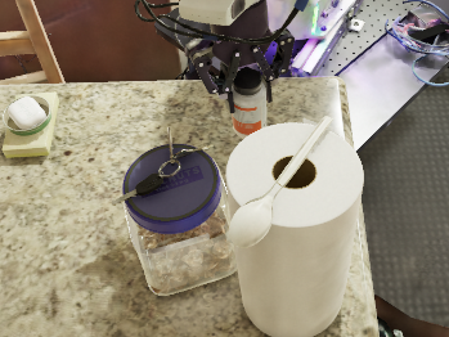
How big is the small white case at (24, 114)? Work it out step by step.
Physical size ≈ 4.2 cm
Opposite edges: (15, 122), (37, 104)
Size in pixels = √((37 - 15)² + (122 - 104)²) = 28 px
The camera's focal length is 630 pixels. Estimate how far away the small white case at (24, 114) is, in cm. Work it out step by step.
Distance = focal length · physical size / size in pixels = 630 · 4.2 / 28 = 94.5 cm
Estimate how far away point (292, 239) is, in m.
0.592
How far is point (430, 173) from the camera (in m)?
2.128
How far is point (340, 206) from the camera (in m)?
0.589
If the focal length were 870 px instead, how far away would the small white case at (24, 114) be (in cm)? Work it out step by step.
Distance = focal length · physical size / size in pixels = 870 · 4.2 / 28 = 130.5 cm
